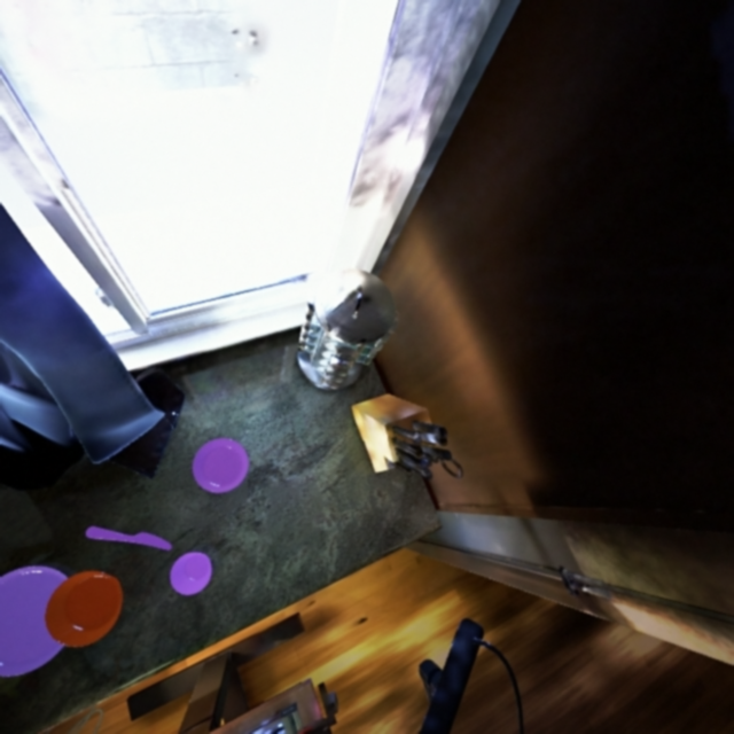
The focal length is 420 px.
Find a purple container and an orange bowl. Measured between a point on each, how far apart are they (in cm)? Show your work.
Purple container: at (210, 461), depth: about 97.7 cm
Orange bowl: at (69, 625), depth: about 75.7 cm
Offset in the image plane: about 30.3 cm
Depth offset = 97.7 - 75.7 = 22.0 cm
Distance = sqrt(offset in the image plane^2 + depth offset^2) = sqrt(30.3^2 + 22.0^2) = 37.4 cm
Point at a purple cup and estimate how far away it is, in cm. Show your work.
Position in the image: (188, 572)
Edge pixels: (190, 552), (190, 593)
Size in the image = 593 - 552 = 41 px
True size: about 8.8 cm
Depth = focal length * true size / size in the image = 420 * 8.8 / 41 = 90.1 cm
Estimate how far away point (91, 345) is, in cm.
62.1
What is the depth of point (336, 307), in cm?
80.3
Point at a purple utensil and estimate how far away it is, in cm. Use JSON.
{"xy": [153, 541], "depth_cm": 90.3}
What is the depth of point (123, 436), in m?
0.877
